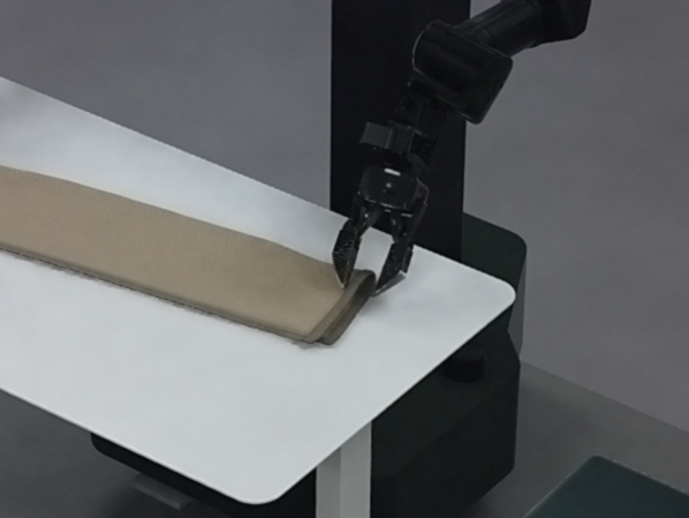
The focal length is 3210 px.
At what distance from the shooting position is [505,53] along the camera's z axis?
4.434 meters

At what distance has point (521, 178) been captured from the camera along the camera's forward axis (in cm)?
603.2

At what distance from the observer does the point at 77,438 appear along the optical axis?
17.685 ft

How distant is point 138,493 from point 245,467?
1.226 metres

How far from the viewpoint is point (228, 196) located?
15.075 feet

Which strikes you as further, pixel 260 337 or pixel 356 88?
pixel 356 88

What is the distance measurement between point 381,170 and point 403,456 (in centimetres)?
64.5

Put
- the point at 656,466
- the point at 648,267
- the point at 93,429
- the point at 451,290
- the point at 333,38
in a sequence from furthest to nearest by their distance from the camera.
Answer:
the point at 648,267
the point at 656,466
the point at 333,38
the point at 451,290
the point at 93,429

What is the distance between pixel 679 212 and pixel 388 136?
1.775m

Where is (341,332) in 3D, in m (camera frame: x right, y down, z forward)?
(-0.004, 0.099, 4.311)

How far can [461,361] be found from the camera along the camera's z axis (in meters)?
4.987

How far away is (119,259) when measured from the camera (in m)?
4.444

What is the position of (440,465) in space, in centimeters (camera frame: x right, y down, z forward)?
(14.8, 31.6, 492.3)

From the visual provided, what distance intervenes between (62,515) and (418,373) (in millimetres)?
1161

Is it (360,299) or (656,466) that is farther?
(656,466)

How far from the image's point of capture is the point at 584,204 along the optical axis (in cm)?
596.0

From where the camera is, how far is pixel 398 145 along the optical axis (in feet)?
14.032
